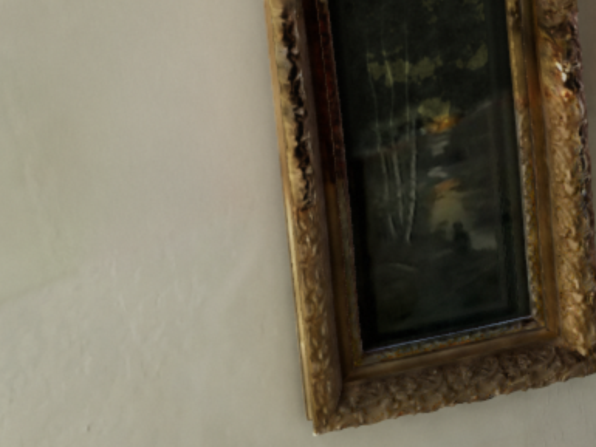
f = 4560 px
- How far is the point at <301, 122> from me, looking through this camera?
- Roughly 14.3 feet.
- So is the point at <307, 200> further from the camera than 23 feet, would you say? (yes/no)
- No.
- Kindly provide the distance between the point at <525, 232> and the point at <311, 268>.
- Roughly 0.8 feet.
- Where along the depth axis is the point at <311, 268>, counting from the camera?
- Roughly 14.5 feet.
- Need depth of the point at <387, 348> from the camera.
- Roughly 14.9 feet.
